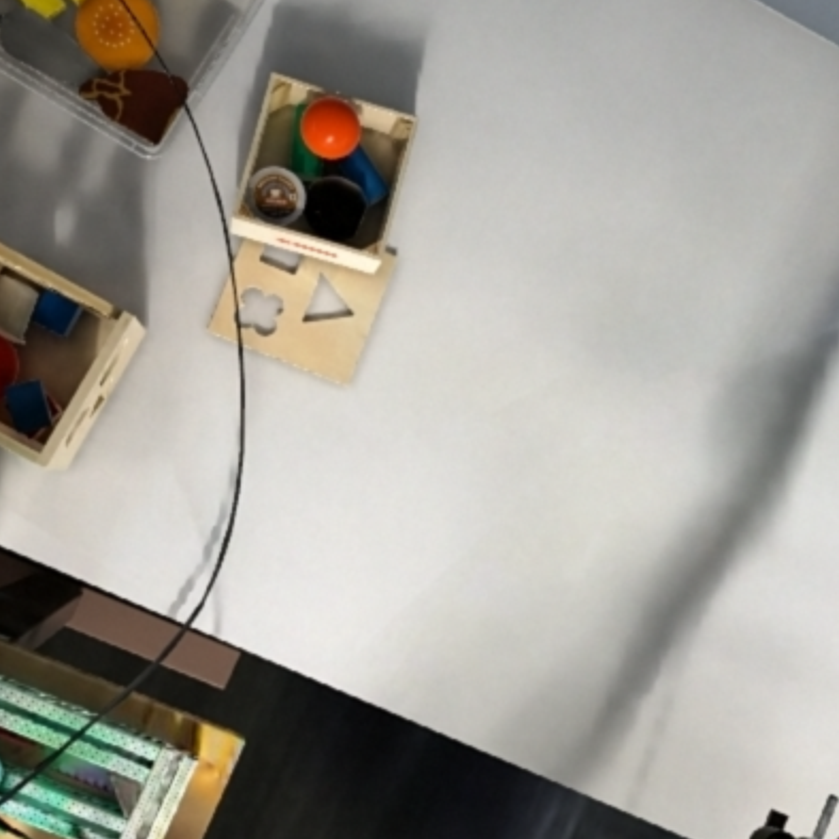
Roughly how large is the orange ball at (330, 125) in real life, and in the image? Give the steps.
Physical size ≈ 4.9 cm
Edge pixels: (330, 98), (330, 157)
Size in the image = 157 - 98 = 59 px
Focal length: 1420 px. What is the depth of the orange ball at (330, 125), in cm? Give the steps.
Distance = focal length * physical size / size in the image = 1420 * 4.9 / 59 = 117.9 cm
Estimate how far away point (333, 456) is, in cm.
128.9
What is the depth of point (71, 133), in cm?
123.9
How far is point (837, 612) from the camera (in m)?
1.390
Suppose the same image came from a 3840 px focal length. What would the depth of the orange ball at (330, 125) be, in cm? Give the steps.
Distance = focal length * physical size / size in the image = 3840 * 4.9 / 59 = 318.9 cm
